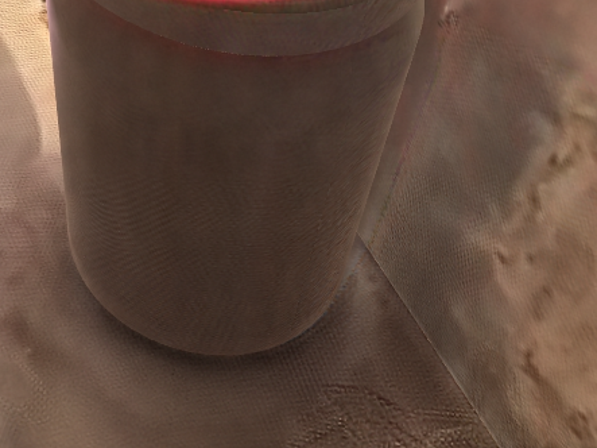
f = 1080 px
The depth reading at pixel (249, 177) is 32.8 cm.
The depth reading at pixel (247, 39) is 28.0 cm.
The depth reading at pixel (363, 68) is 30.9 cm.
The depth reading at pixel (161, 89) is 30.1 cm.
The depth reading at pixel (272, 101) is 30.1 cm.
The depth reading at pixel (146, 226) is 36.2 cm.
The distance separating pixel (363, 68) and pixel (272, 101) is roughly 2.9 cm.
